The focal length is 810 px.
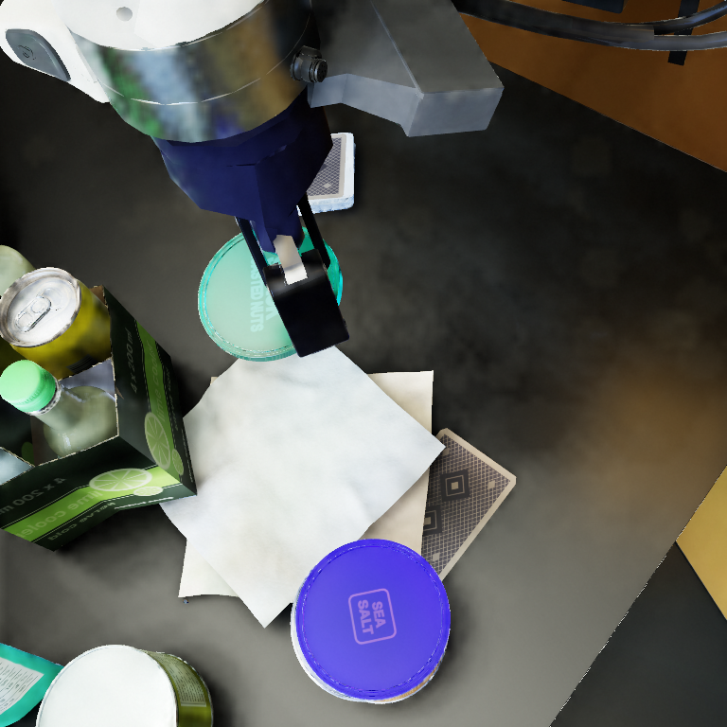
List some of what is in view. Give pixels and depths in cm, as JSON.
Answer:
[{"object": "white napkin", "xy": [274, 506], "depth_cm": 54.9}, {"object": "playing card", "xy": [448, 519], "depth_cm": 53.3}]

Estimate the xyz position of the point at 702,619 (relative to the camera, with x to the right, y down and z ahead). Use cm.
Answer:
(31.6, 23.8, 75.2)

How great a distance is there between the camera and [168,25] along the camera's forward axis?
0.256 metres

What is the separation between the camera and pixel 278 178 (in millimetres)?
340

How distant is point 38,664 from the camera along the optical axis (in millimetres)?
505

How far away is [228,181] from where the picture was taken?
0.336 meters

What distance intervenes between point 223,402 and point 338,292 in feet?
0.575

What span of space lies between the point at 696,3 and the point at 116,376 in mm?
701

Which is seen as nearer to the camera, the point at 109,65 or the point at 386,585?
the point at 109,65

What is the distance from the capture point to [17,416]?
47.7cm

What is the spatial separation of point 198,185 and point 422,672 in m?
0.279

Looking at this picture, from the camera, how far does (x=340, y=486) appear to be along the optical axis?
54.3 centimetres

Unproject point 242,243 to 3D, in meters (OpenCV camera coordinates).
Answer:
(-0.072, -0.072, 0.484)

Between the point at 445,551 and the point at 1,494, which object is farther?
the point at 445,551

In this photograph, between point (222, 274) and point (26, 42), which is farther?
point (222, 274)

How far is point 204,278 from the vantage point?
1.578 ft

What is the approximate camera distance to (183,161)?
0.329m

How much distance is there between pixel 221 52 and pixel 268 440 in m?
0.341
